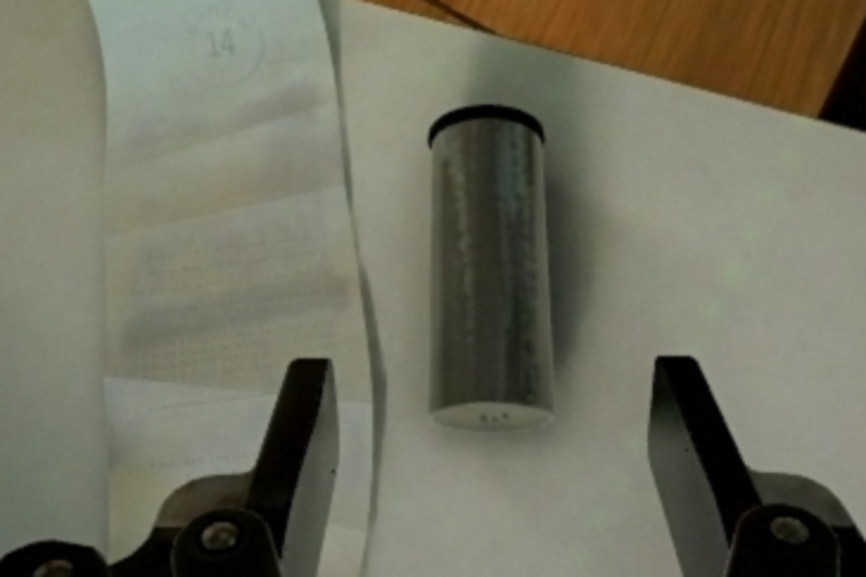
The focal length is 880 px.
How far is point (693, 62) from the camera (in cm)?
111.4
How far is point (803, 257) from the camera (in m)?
0.248
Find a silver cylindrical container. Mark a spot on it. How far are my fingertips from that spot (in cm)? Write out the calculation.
Where the fingertips would meet: pixel (492, 387), depth ≈ 15.7 cm
Silver cylindrical container: pixel (470, 222), depth ≈ 22.9 cm
Forward = object depth - fingertip depth = 22.9 - 15.7 = 7.2 cm
Right of the fingertips ≈ -0.3 cm
Down from the fingertips ≈ -2.7 cm
Straight-line distance = √(forward² + right² + down²) = √(7.2² + (-0.3)² + (-2.7)²) = 7.7 cm
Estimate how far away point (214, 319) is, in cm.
25.8
